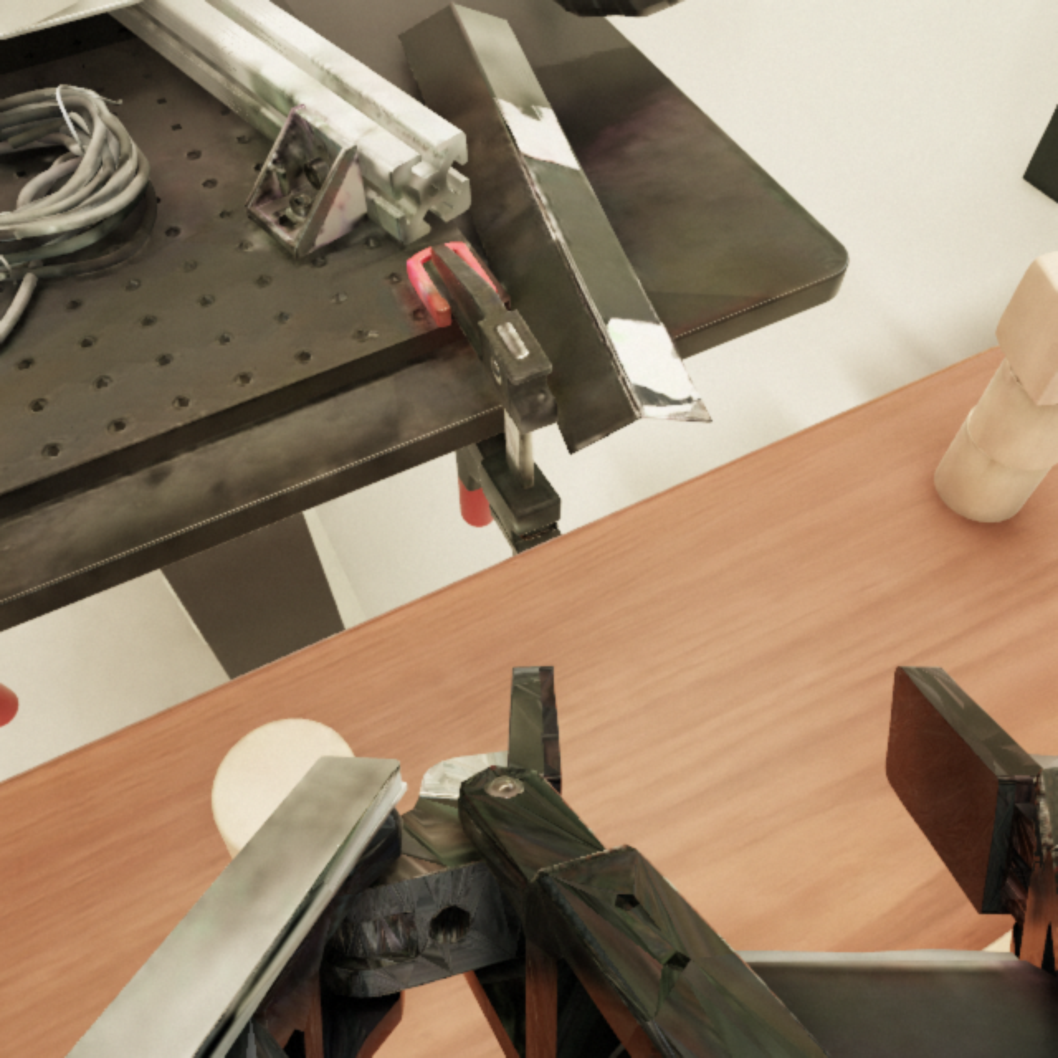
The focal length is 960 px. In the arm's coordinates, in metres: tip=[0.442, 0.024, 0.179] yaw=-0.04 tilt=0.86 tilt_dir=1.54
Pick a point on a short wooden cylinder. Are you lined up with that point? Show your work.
Short wooden cylinder: pixel (1004, 488)
Going straight down, the gripper lands at: (658, 864)
Offset right in the picture ~ 0.113 m
Offset up in the picture ~ 0.109 m
Picture right, in the arm's axes = (cos(yaw), sin(yaw)) = (cos(-0.04), sin(-0.04)) = (0.999, -0.040)
Picture up, in the arm's axes = (-sin(yaw), cos(yaw)) = (0.040, 0.999)
Move = offset right * picture right + offset up * picture up = 0.113 * (0.999, -0.040) + 0.109 * (0.040, 0.999) = (0.117, 0.104) m
New position = tip + move = (0.442, 0.024) + (0.117, 0.104) = (0.559, 0.128) m
Length of the move = sqrt(0.117**2 + 0.104**2) = 0.157 m
Lined up (within 0.02 m)? 0.157 >= 0.02, so no
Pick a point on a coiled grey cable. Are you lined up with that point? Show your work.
Coiled grey cable: pixel (108, 141)
Going straight down, the gripper lands at: (658, 864)
Offset right in the picture ~ -0.223 m
Offset up in the picture ~ 0.313 m
Picture right, in the arm's axes = (cos(yaw), sin(yaw)) = (cos(-0.04), sin(-0.04)) = (0.999, -0.040)
Picture up, in the arm's axes = (-sin(yaw), cos(yaw)) = (0.040, 0.999)
Move = offset right * picture right + offset up * picture up = -0.223 * (0.999, -0.040) + 0.313 * (0.040, 0.999) = (-0.210, 0.322) m
New position = tip + move = (0.442, 0.024) + (-0.210, 0.322) = (0.232, 0.346) m
Length of the move = sqrt((-0.210)**2 + 0.322**2) = 0.384 m
Lined up (within 0.02 m)? 0.384 >= 0.02, so no
